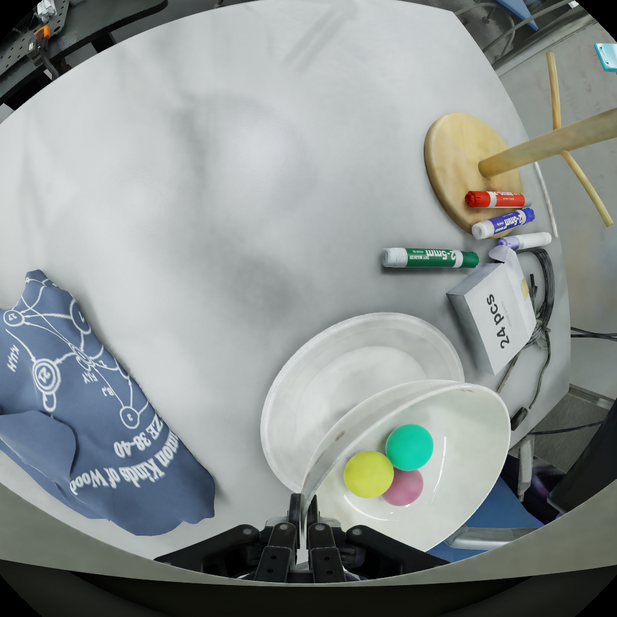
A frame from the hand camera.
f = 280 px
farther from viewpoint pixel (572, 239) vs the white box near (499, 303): Pixel (572, 239).
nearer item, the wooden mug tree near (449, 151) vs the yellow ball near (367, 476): The yellow ball.
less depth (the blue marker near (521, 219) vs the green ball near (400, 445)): The green ball.
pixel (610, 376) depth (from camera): 0.590 m.
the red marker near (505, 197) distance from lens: 0.253 m.
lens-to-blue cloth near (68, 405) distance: 0.203 m.
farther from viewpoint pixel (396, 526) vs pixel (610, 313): Pixel (610, 313).
